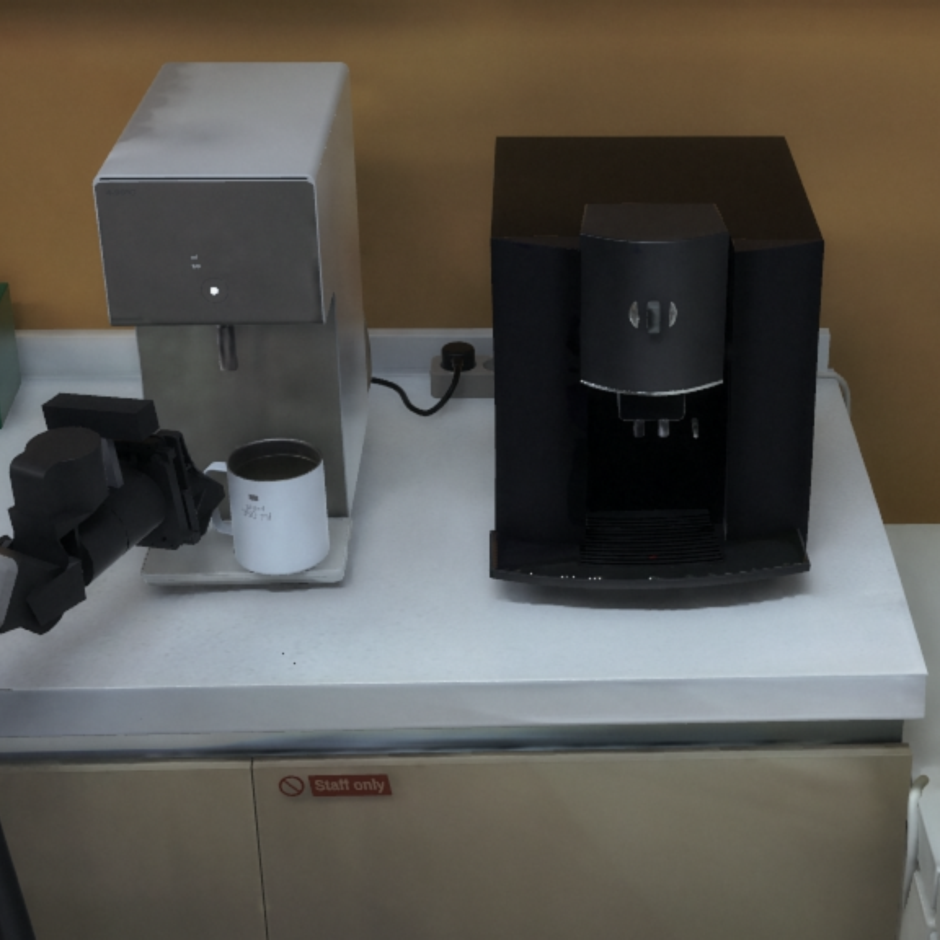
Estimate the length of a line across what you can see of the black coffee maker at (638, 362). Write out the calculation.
True size ≈ 28.1 cm
Edges: (494, 362), (817, 362)
Apparent size = 817 − 494 = 323 px
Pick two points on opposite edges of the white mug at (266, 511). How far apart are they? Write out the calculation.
True size ≈ 12.3 cm
Edges: (261, 440), (272, 575)
Apparent size = √((272 − 261)² + (575 − 440)²) = 135 px
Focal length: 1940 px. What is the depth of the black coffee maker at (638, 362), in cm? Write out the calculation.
Distance from the camera = focal length × true size / apparent size = 1940 × 28.1 / 323 = 168.8 cm
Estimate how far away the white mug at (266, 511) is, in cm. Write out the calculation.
Distance from the camera = focal length × true size / apparent size = 1940 × 12.3 / 135 = 176.8 cm
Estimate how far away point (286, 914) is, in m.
1.733
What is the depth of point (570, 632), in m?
1.690
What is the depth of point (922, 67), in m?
2.044
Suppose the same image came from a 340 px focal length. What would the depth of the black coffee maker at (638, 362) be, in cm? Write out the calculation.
Distance from the camera = focal length × true size / apparent size = 340 × 28.1 / 323 = 29.6 cm
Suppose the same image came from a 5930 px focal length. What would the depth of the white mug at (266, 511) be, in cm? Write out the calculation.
Distance from the camera = focal length × true size / apparent size = 5930 × 12.3 / 135 = 540.3 cm
